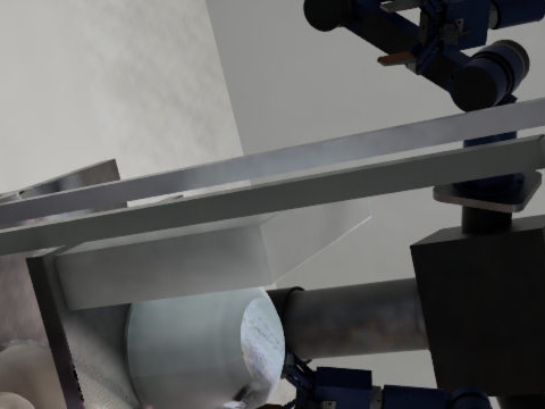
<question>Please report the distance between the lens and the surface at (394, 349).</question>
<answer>2.03 meters</answer>
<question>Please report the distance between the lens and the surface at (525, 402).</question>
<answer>1.93 meters</answer>
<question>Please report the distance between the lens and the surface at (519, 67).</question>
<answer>1.82 meters</answer>
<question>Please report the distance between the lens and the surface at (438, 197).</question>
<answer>1.89 meters</answer>
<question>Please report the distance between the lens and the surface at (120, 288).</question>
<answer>1.13 meters</answer>
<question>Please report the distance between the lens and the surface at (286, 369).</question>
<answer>1.52 meters</answer>
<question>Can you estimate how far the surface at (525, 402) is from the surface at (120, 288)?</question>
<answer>1.04 meters</answer>
